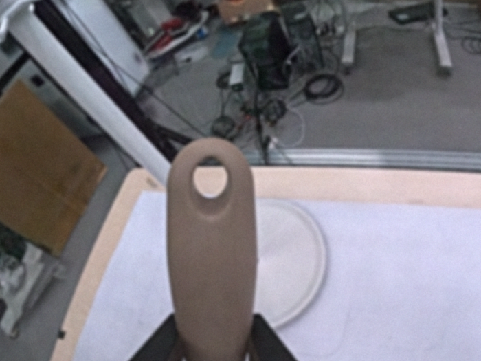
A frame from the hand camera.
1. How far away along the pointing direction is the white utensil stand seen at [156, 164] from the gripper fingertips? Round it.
About 0.16m.
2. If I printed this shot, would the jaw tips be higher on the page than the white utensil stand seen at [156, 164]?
No.
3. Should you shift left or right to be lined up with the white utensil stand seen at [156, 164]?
Left.
